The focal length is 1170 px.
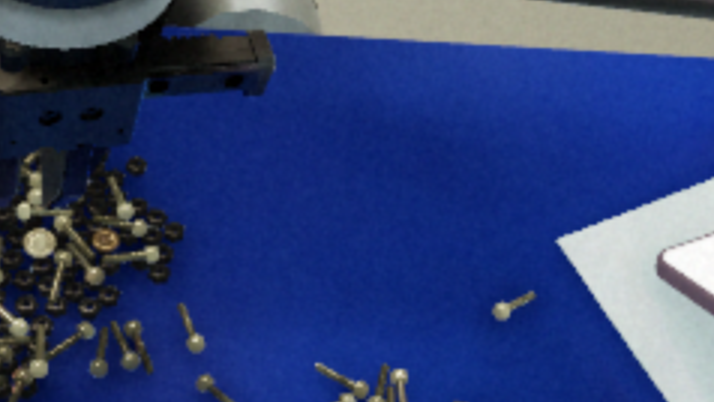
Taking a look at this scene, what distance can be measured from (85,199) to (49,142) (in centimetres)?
15.8

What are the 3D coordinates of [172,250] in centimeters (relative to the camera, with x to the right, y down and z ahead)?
(-6.8, 1.8, 42.7)

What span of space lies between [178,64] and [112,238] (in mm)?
145

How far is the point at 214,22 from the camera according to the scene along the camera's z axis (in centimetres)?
59.0

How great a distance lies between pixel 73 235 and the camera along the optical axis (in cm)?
41.6

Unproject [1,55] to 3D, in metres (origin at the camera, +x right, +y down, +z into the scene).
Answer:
(-0.079, -0.032, 0.254)

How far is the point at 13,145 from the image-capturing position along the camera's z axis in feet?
0.90

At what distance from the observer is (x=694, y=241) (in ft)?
1.57

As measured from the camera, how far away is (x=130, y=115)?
0.28m

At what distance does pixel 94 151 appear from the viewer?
0.33 metres

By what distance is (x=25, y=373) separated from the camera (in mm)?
376

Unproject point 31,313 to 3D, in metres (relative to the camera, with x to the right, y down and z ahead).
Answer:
(-0.113, 0.039, 0.398)

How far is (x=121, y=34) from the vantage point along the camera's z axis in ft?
0.85

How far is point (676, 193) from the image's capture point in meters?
0.50
